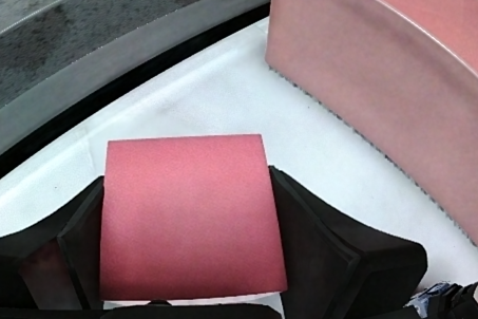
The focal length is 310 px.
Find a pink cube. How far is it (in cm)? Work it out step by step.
Pixel: (177, 192)
Edge pixels: (101, 224), (277, 216)
Apparent span = sqrt((277 - 101)**2 + (224 - 216)**2) = 176 px
Actual span ~ 5.9 cm
Depth = focal length * actual span / apparent span = 310 * 5.9 / 176 = 10.4 cm
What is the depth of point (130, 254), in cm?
9.4
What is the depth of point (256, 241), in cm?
9.6
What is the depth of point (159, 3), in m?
0.17
